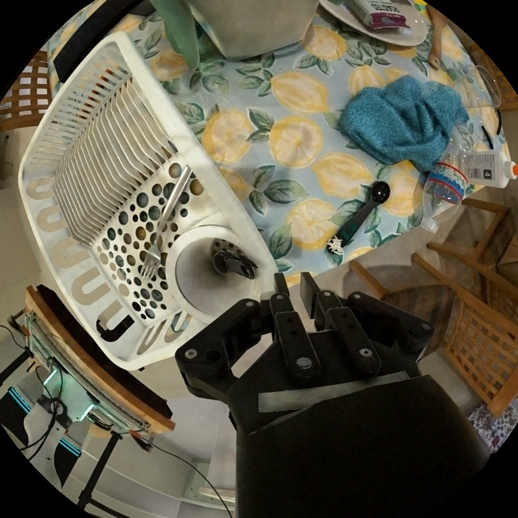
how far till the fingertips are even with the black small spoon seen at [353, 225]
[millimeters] 125 mm
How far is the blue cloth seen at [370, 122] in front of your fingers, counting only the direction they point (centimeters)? 9.5 cm
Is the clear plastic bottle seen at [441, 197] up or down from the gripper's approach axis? up
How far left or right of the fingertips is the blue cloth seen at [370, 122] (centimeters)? 12.0 cm right
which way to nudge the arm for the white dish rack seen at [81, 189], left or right left
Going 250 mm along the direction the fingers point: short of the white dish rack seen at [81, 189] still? no
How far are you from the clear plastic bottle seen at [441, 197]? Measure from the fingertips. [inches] 10.1 in
